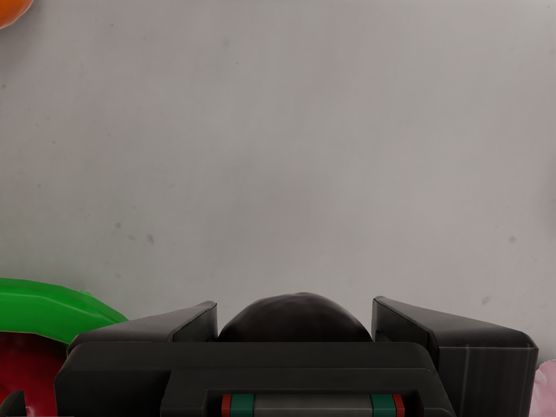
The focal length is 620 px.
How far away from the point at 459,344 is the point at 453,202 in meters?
0.26

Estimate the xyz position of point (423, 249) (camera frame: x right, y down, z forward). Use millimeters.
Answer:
(87, 25, 371)

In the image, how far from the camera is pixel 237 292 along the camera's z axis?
0.35 metres

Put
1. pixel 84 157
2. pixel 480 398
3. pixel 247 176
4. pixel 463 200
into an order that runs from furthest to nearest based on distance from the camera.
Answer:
pixel 463 200, pixel 247 176, pixel 84 157, pixel 480 398

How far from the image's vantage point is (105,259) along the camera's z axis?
328 mm

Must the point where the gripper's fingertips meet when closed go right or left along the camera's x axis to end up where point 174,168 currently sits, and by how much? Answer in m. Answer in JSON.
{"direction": "left", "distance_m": 0.059}

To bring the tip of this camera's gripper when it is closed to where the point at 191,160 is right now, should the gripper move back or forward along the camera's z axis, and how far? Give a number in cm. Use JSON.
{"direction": "forward", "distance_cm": 12.8}

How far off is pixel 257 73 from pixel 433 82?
0.325 feet

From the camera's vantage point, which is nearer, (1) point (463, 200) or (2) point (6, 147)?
(2) point (6, 147)

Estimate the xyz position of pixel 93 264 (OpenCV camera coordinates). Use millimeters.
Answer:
(-97, 29, 327)

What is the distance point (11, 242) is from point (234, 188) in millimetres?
117

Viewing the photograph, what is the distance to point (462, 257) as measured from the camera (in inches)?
14.90

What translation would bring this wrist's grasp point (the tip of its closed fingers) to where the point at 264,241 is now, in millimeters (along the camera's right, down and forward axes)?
(-13, -15, 151)

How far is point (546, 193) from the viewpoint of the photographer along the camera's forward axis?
379mm

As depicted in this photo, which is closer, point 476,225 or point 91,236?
point 91,236

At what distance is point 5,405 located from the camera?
98 millimetres

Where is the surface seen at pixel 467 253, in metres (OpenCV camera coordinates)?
(0.116, 0.028, 0.379)

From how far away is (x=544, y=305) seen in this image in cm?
40.4

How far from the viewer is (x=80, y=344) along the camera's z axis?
0.12 m

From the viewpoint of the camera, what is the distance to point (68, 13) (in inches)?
11.42

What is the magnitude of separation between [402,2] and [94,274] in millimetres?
217

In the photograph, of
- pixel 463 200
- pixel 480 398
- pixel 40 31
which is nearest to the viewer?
pixel 480 398

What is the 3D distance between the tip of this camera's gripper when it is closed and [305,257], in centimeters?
16.0

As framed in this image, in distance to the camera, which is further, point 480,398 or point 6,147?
point 6,147

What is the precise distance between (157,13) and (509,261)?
25.5 cm

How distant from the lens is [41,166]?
1.007ft

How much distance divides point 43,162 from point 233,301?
0.13m
